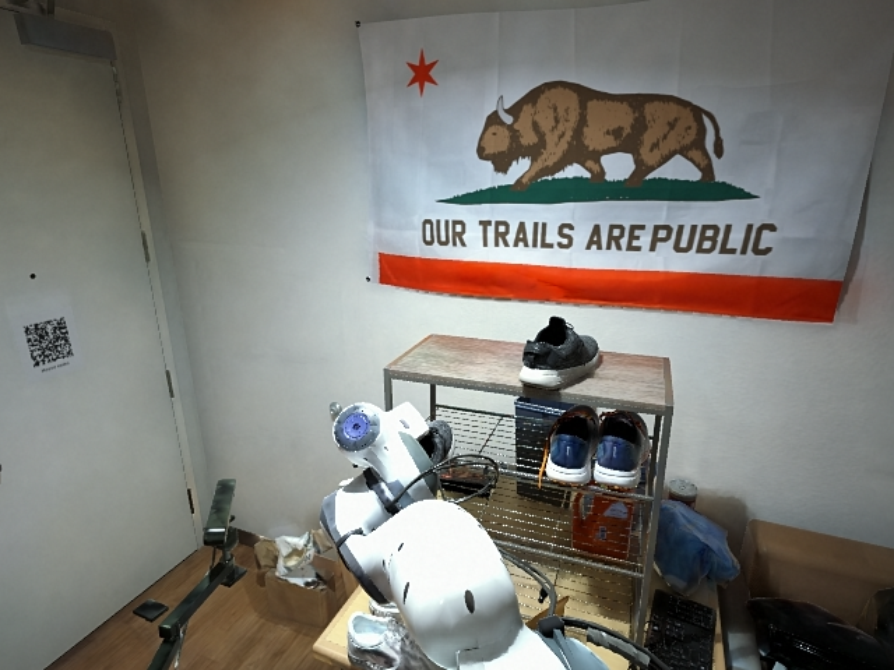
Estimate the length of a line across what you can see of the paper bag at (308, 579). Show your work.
Physical span ≈ 29.6 cm
Endpoints: (265, 583), (333, 577)
Apparent span = sqrt((333 - 265)^2 + (583 - 577)^2) = 68 px
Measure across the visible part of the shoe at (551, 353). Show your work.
Physical span ≈ 12.2 cm
Endpoints: (535, 337), (575, 378)
Apparent span = sqrt((575 - 535)^2 + (378 - 337)^2) = 57 px
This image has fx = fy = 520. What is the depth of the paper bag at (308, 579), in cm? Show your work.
Distance = focal length * physical span / apparent span = 520 * 29.6 / 68 = 226.4 cm
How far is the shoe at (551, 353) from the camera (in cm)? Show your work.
Distance = focal length * physical span / apparent span = 520 * 12.2 / 57 = 111.3 cm
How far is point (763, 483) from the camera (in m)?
1.587
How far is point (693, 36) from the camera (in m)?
1.360
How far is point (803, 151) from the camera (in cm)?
132.8
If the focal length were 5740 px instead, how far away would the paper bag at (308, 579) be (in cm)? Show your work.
Distance = focal length * physical span / apparent span = 5740 * 29.6 / 68 = 2498.6 cm
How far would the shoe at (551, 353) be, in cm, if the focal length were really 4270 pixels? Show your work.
Distance = focal length * physical span / apparent span = 4270 * 12.2 / 57 = 913.9 cm
